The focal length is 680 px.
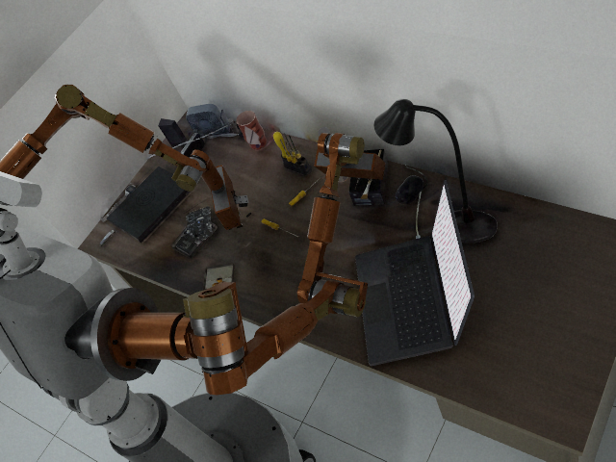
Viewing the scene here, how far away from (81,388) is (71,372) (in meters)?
0.06

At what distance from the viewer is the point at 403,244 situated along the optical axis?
1.75 metres

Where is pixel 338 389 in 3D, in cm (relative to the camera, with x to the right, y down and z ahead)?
(10.7, 56.1, 240.8)

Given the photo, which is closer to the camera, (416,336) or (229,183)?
(416,336)

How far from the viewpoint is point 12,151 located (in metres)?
1.61

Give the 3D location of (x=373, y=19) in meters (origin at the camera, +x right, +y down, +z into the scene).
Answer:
(0.148, -0.475, 1.529)

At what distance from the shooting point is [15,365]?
4.564 feet

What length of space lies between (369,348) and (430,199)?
465mm

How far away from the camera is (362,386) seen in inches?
94.00

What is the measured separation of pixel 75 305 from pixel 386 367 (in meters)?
0.73

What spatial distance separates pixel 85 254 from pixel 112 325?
167mm

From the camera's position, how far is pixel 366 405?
7.685 feet

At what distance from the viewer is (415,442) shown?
7.287 feet

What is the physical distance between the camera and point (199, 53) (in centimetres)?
203.4

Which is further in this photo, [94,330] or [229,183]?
[229,183]

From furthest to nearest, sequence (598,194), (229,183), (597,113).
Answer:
(229,183) > (598,194) > (597,113)

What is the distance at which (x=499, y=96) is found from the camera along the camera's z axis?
1.52 meters
